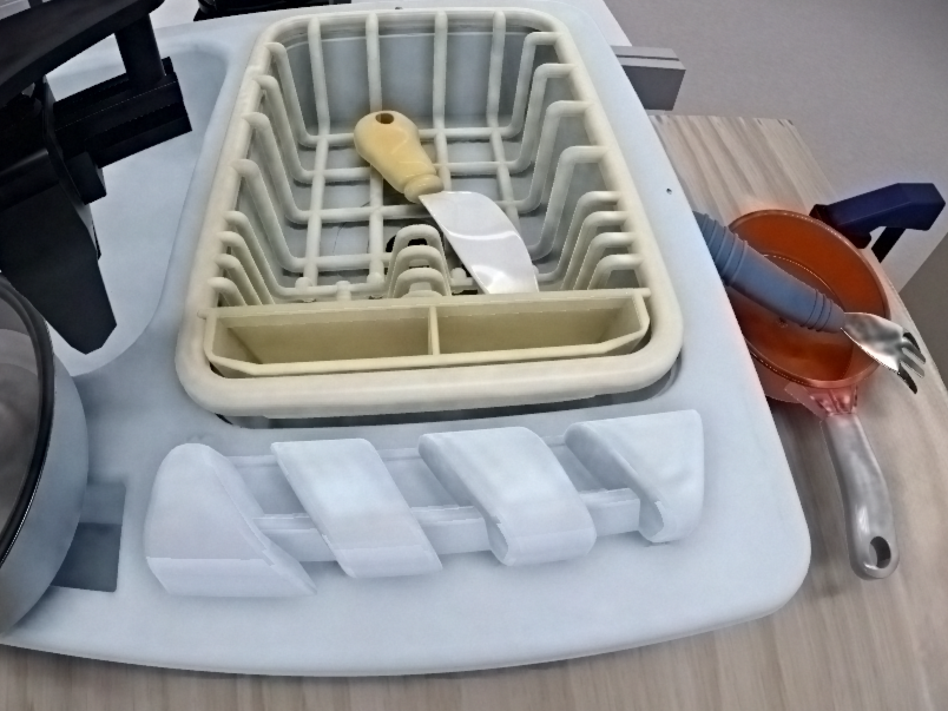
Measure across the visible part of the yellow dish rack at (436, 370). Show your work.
Physical size ~ 13.1 cm
Edges: (201, 221), (640, 197)
Size in pixels = sqrt((640 - 201)**2 + (221 - 197)**2) = 440 px
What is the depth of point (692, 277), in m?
0.17
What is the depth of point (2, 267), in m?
0.08
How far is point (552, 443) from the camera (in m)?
0.14
